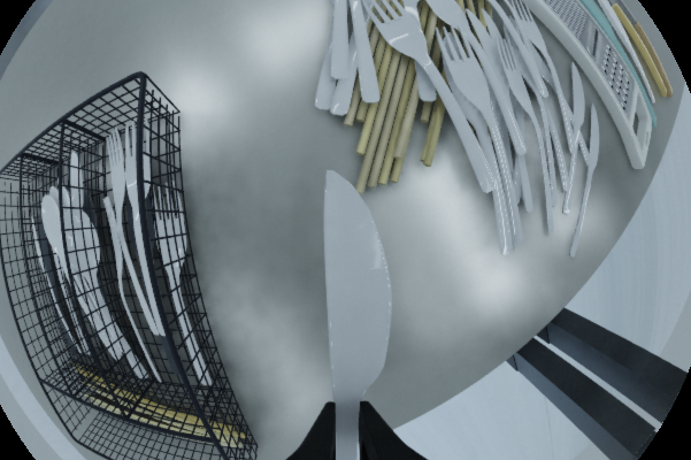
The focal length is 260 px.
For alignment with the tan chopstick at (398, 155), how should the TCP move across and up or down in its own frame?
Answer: Right: 33mm, then up: 104mm.
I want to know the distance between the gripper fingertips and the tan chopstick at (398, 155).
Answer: 135mm.
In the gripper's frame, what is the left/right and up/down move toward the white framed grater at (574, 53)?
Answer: Right: 240mm, then up: 240mm.
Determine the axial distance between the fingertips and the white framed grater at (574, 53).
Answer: 89mm.
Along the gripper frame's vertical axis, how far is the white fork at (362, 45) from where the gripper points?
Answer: Up: 179mm.
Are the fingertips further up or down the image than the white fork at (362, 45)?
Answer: Down.
